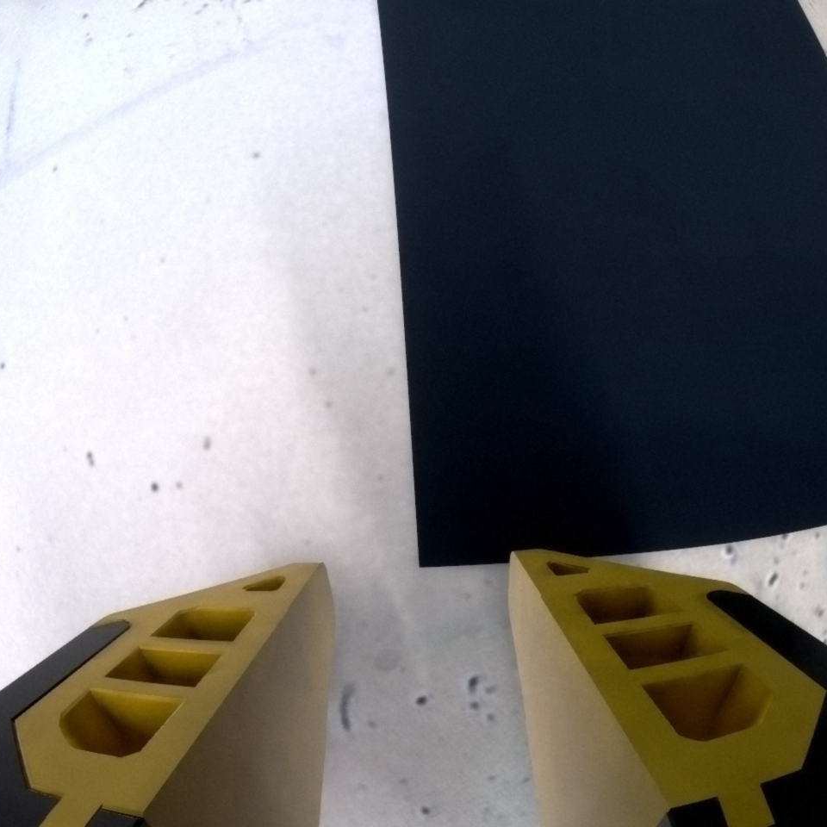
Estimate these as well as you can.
In the wrist image, what vertical offset does the spot at (778, 370) have from the end effector's pointing axis?
Answer: Up 0.022 metres.
How far across, left or right, is the spot at (211, 55) from the jaws?
Answer: Left 0.065 metres.
Where along the depth axis is the spot at (327, 100), counting from the camera?
Answer: 0.141 metres.
